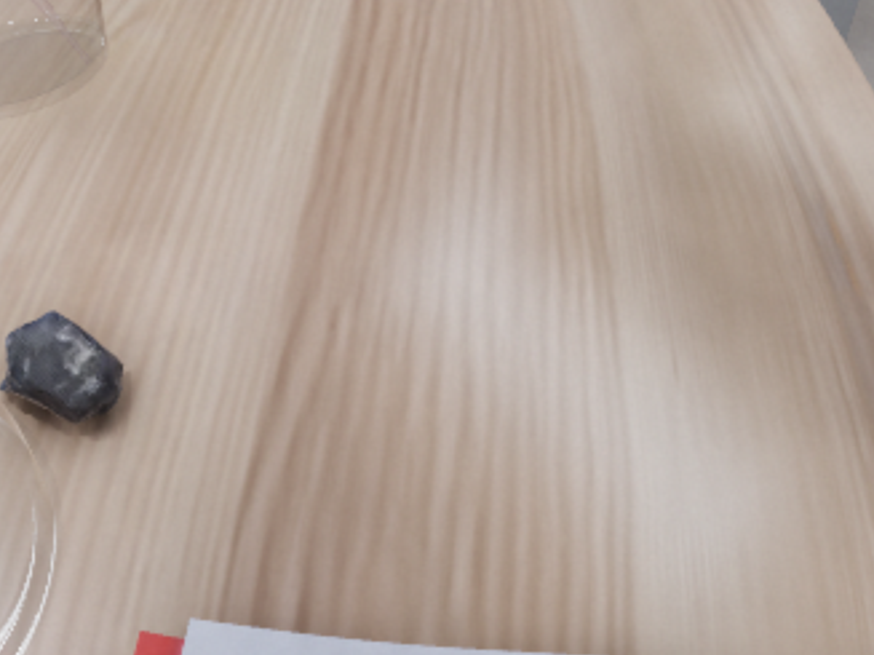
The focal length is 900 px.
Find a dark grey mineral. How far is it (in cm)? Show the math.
Position in the image: (44, 370)
Edge pixels: (43, 408), (80, 329)
Span in the image = sqrt((80 - 43)**2 + (408 - 329)**2) = 87 px
Physical span ~ 1.9 cm
Depth = focal length * physical span / span in the image = 900 * 1.9 / 87 = 19.7 cm
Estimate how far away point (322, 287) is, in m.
0.22
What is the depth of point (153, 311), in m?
0.22
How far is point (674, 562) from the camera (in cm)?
17.5
